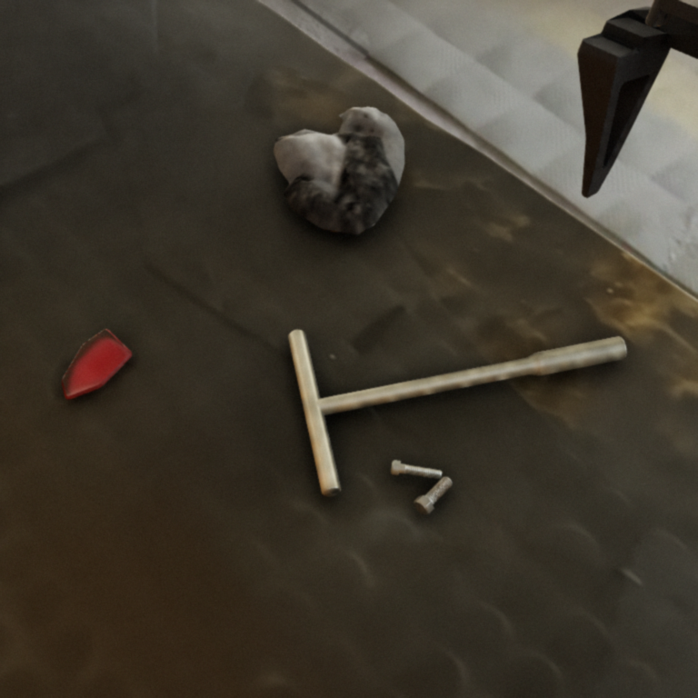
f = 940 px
**How far back from the lens is point (595, 516)?
Options: 44.8 centimeters | 181.1 centimeters | 113.7 centimeters | 71.4 centimeters**
44.8 centimeters

**How far does the screw located at (410, 470) lie from the point of view of this shot?
Options: 21.4 centimeters | 45.9 centimeters**
45.9 centimeters

**which one closer to camera, point (493, 177) or the hex bolt located at (423, 503)?
Options: the hex bolt located at (423, 503) | point (493, 177)**
the hex bolt located at (423, 503)

**Depth reading at the red plastic scrap located at (107, 356)?
Options: 25.0 centimeters | 50.6 centimeters | 35.6 centimeters | 17.6 centimeters**
50.6 centimeters

